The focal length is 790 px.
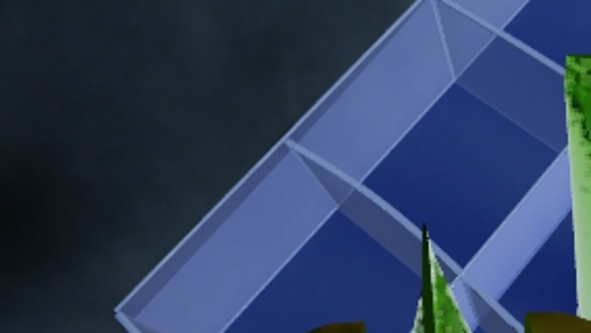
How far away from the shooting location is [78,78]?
0.158 metres

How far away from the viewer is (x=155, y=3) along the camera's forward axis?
16.0cm

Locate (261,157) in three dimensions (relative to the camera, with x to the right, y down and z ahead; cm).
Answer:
(-0.9, -0.3, 22.3)

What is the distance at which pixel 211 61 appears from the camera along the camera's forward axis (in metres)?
0.183

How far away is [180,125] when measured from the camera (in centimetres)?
18.9

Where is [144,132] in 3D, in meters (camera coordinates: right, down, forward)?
(-0.033, -0.008, 0.182)

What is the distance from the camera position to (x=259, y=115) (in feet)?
0.688

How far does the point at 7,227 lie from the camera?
0.170m

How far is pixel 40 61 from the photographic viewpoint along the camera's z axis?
149mm

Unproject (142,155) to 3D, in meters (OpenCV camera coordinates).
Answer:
(-0.034, -0.003, 0.186)

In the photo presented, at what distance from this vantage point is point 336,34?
0.212 metres

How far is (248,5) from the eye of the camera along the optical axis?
0.180 m
